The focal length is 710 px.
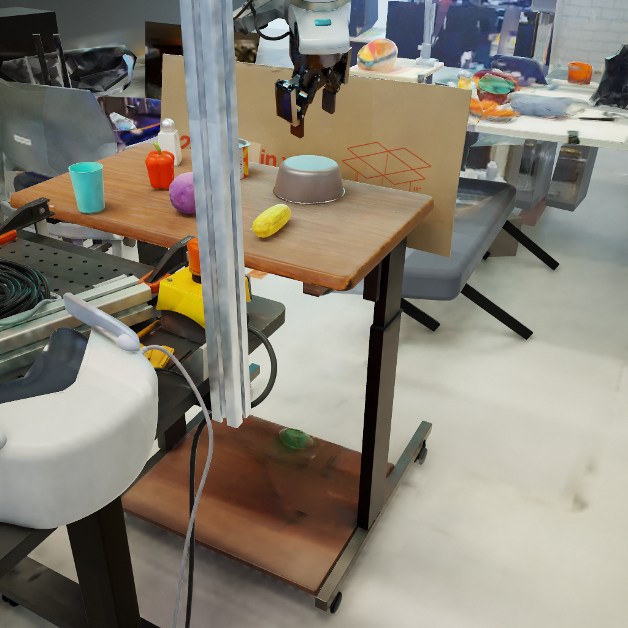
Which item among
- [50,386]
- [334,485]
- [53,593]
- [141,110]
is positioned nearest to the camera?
[50,386]

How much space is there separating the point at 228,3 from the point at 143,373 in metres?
0.305

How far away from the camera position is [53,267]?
0.911m

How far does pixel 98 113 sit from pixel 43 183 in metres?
0.515

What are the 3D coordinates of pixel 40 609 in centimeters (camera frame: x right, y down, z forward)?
(-48.9, 52.9, 126.9)

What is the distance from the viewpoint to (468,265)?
202.0 centimetres

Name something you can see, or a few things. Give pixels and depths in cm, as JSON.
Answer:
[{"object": "clamp", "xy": [25, 216], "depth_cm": 99.7}, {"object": "metal bowl", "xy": [298, 173], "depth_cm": 110.9}, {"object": "white equipment", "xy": [80, 421], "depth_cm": 54.9}, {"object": "turquoise cup", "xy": [79, 174], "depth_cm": 103.1}]

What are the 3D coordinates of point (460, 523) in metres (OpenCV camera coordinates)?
(0.323, 0.461, 1.562)

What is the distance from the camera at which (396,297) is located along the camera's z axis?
122.5cm

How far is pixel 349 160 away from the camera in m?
1.245

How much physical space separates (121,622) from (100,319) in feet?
2.415

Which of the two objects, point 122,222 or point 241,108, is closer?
point 122,222

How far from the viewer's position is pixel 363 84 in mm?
1193

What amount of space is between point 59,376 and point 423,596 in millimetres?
1028

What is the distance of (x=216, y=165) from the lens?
0.586m

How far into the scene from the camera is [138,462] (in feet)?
1.944

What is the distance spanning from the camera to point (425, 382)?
6.632 ft

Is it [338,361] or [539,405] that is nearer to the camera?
[539,405]
